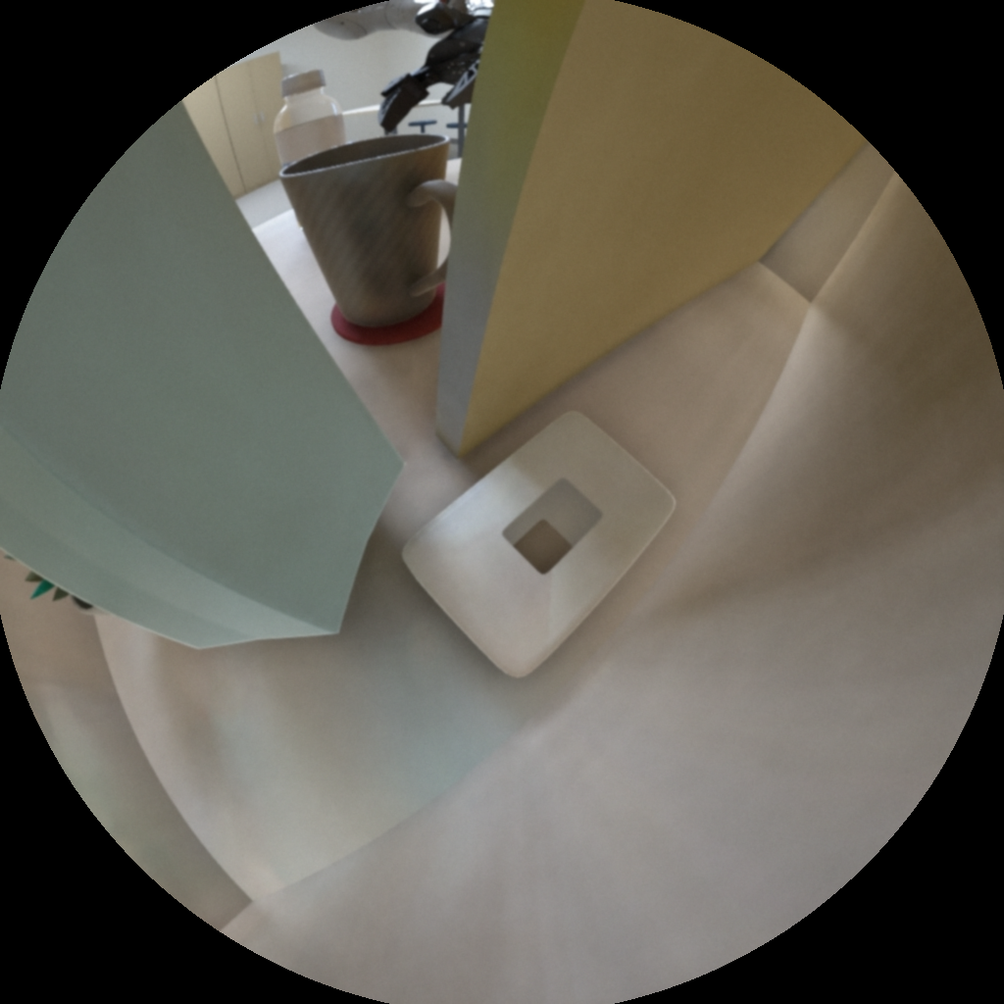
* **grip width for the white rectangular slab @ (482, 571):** 0.052m
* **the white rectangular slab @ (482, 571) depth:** 0.100m
